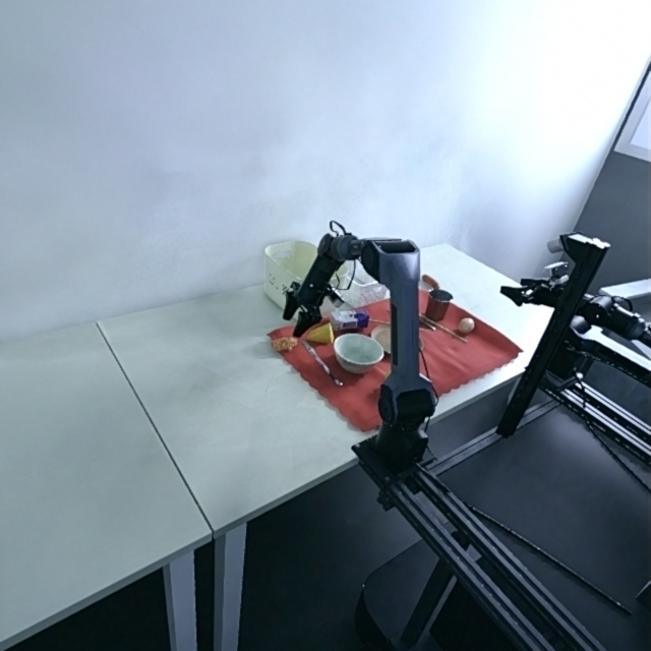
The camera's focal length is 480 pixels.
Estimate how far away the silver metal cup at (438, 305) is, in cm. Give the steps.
True size: about 10.2 cm
Endpoints: (436, 321), (441, 289)
Apparent size = sqrt((441 - 436)^2 + (321 - 289)^2) = 32 px
Depth = focal length * true size / apparent size = 480 * 10.2 / 32 = 153.0 cm
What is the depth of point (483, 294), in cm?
167.7
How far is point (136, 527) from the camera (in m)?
0.800
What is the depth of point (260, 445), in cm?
98.2
